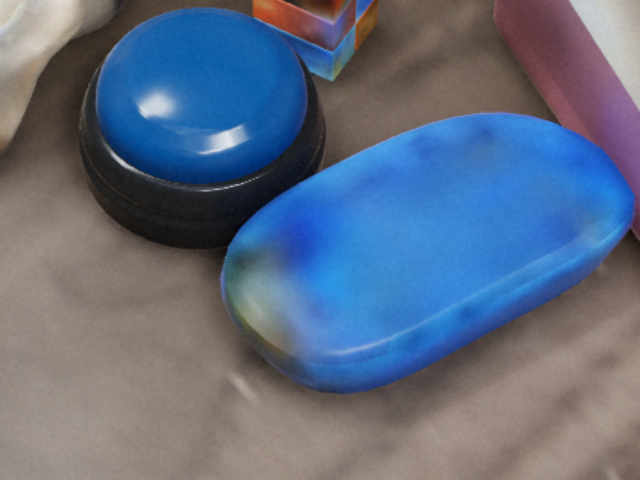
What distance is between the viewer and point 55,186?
1.056 meters

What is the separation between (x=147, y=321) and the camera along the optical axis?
3.350 feet

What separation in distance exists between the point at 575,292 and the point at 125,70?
178mm

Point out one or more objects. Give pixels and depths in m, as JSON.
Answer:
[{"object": "blue buzzer", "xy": [183, 89], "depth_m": 1.017}, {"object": "blue case", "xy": [349, 247], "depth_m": 1.003}]

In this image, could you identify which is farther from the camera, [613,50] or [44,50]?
[44,50]

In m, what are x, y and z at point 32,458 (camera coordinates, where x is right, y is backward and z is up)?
(-0.098, -0.986, -0.075)

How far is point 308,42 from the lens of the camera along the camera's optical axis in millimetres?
1078

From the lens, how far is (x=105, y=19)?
3.596 feet

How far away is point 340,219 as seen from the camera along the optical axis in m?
1.011

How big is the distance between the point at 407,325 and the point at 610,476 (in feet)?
0.282

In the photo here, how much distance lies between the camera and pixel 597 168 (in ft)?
3.370

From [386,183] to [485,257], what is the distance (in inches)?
1.83

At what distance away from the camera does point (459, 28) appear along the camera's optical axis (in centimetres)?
110.5

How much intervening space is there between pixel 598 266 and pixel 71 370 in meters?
0.191

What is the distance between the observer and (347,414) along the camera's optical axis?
0.999 meters

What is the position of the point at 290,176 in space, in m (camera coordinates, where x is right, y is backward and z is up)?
(-0.010, -1.028, 0.023)
